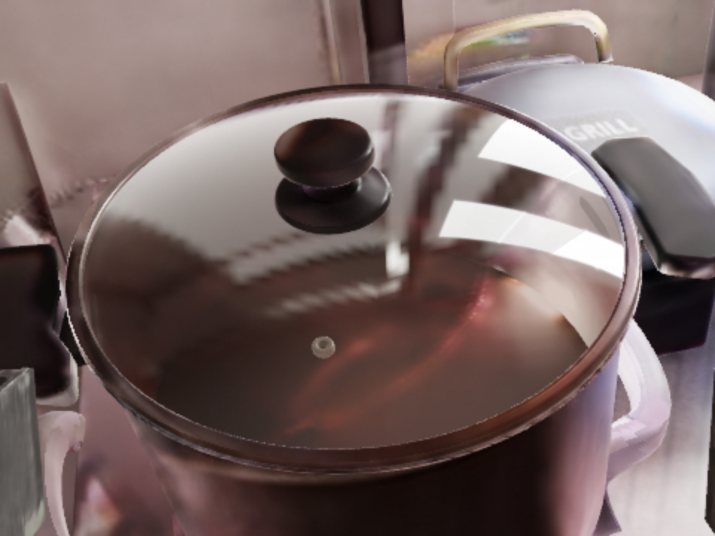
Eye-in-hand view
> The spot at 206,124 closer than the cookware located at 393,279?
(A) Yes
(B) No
(B) No
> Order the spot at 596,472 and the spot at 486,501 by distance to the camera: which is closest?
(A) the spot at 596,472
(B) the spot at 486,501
(B) the spot at 486,501
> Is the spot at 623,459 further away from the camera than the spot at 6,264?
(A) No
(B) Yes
(B) Yes
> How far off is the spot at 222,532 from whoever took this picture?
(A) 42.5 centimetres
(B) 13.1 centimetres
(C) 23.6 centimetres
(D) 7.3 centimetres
(A) 42.5 centimetres
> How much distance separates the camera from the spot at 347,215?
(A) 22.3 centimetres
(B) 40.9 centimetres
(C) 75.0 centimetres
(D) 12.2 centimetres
(B) 40.9 centimetres
